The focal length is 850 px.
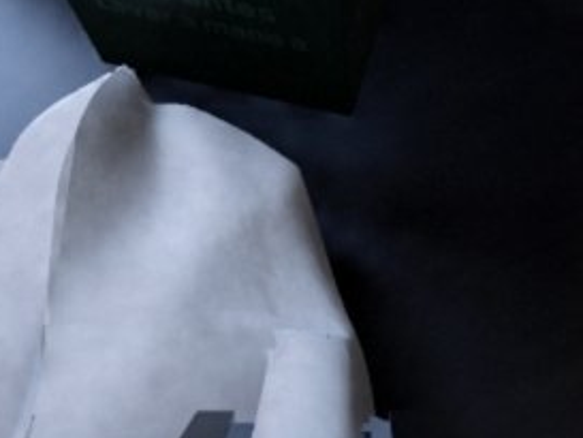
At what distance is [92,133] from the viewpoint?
10.2 centimetres

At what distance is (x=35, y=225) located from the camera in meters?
0.097

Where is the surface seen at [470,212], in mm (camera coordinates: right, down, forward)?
(29, -1, 137)

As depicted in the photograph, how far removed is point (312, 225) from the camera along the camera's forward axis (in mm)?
113

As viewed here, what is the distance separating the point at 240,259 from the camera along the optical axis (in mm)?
97

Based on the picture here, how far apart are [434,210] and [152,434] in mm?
67

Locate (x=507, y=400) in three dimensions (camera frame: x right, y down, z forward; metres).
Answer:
(0.032, 0.027, 0.126)

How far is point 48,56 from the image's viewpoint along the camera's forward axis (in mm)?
153

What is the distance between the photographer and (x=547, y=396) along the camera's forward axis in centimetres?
12.6

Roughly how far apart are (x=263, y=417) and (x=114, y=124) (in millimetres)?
43

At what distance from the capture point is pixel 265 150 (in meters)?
0.115

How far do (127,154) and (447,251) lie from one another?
5.7 cm

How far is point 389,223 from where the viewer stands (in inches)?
5.41

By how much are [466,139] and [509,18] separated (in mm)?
26

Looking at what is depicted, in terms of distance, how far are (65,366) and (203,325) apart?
0.014m

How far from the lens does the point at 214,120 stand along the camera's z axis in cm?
11.7

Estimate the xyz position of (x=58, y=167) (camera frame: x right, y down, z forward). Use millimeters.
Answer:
(-26, -6, 99)
